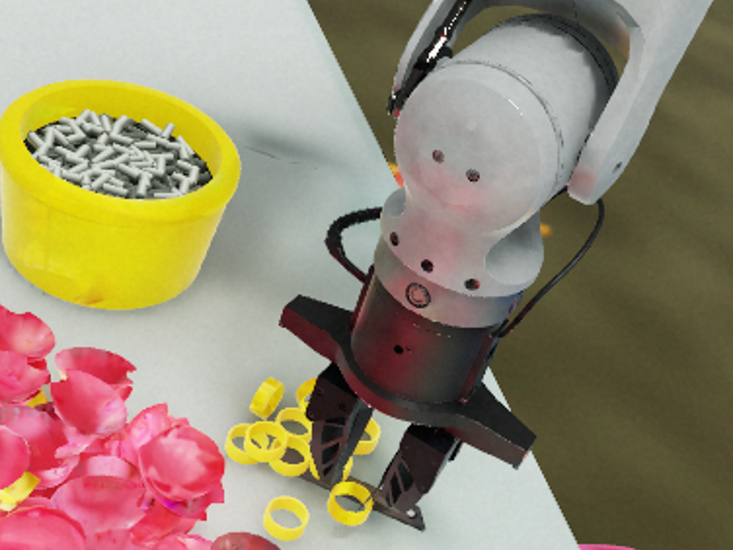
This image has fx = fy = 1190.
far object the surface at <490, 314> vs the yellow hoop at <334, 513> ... yellow hoop at <334, 513>
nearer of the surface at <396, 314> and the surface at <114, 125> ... surface at <396, 314>
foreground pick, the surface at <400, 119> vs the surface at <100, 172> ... surface at <400, 119>
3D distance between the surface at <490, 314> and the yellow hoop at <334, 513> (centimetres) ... 17.9
